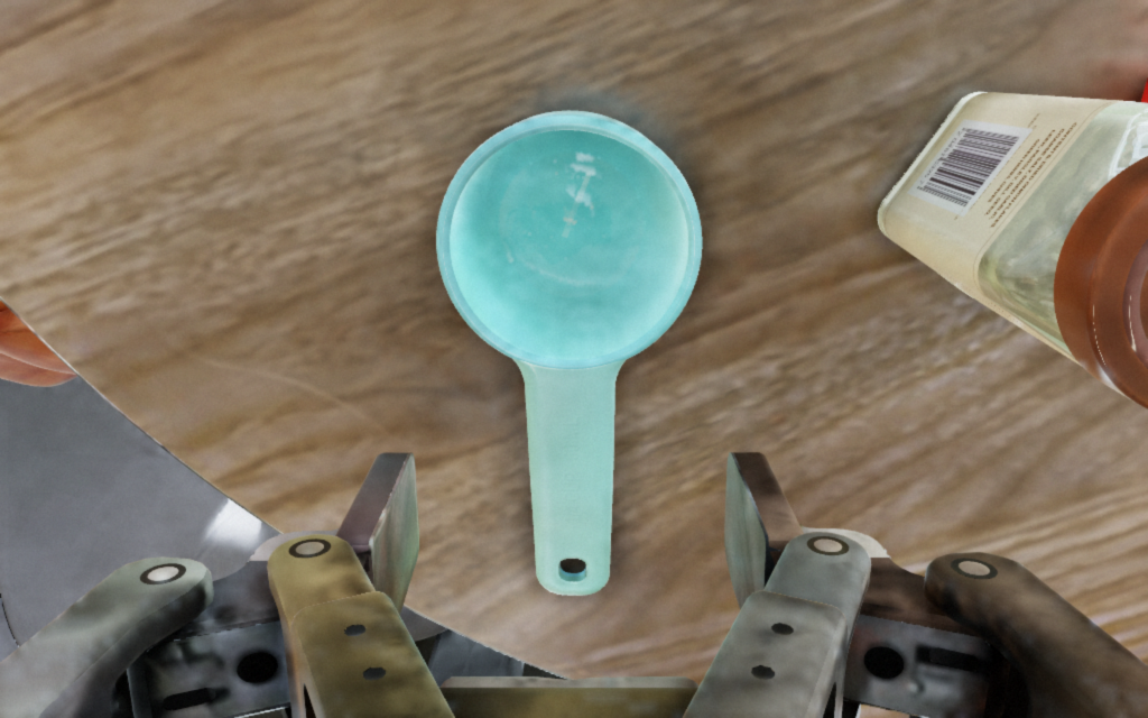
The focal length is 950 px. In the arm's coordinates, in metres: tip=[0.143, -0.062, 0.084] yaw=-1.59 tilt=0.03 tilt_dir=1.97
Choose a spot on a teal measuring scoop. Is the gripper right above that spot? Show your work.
Teal measuring scoop: at (602, 275)
Spot straight below the gripper: (578, 396)
Offset right in the image ≈ 0.005 m
Offset up in the image ≈ 0.026 m
Image right, in the arm's axes = (cos(yaw), sin(yaw)) = (cos(-1.59), sin(-1.59)) = (-0.019, -1.000)
Image up, in the arm's axes = (-sin(yaw), cos(yaw)) = (1.000, -0.019)
Move = offset right × image right + offset up × image up = 0.005 × (-0.019, -1.000) + 0.026 × (1.000, -0.019) = (0.026, -0.005) m
Target = tip + move = (0.143, -0.062) + (0.026, -0.005) = (0.169, -0.067) m
Distance to move = √(0.026² + (-0.005)²) = 0.026 m
Lined up (within 0.02 m)? 0.026 ≥ 0.02, so no
